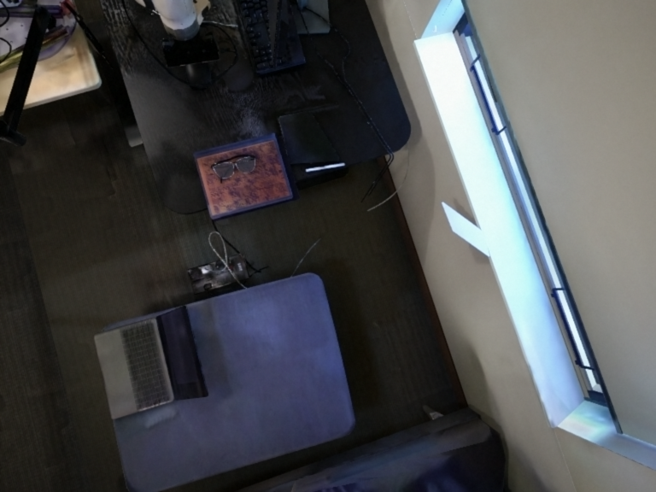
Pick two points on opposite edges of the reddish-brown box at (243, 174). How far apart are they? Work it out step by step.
True size ≈ 23.7 cm
Opposite edges: (202, 186), (283, 164)
Apparent size = √((283 - 202)² + (186 - 164)²) = 84 px
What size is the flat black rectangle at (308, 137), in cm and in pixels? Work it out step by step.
True size ≈ 16.3 cm
Opposite edges: (302, 112), (314, 163)
Apparent size = √((314 - 302)² + (163 - 112)²) = 52 px
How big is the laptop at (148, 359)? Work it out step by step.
True size ≈ 28.9 cm
Opposite edges: (139, 321), (159, 405)
Apparent size = √((159 - 139)² + (405 - 321)²) = 86 px
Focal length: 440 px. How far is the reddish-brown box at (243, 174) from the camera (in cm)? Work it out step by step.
Depth = focal length · true size / apparent size = 440 · 23.7 / 84 = 124.1 cm
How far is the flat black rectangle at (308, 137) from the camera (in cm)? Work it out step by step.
Depth = focal length · true size / apparent size = 440 · 16.3 / 52 = 137.9 cm
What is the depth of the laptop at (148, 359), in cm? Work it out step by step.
Depth = focal length · true size / apparent size = 440 · 28.9 / 86 = 147.9 cm
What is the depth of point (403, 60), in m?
1.525
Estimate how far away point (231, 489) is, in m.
1.877
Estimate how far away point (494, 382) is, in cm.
157.4
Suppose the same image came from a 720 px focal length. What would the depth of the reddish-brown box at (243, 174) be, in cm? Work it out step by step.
Depth = focal length · true size / apparent size = 720 · 23.7 / 84 = 203.1 cm
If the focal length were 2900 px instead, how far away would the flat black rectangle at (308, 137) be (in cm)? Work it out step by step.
Depth = focal length · true size / apparent size = 2900 · 16.3 / 52 = 909.0 cm
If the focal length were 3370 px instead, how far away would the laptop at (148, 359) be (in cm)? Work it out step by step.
Depth = focal length · true size / apparent size = 3370 · 28.9 / 86 = 1132.5 cm
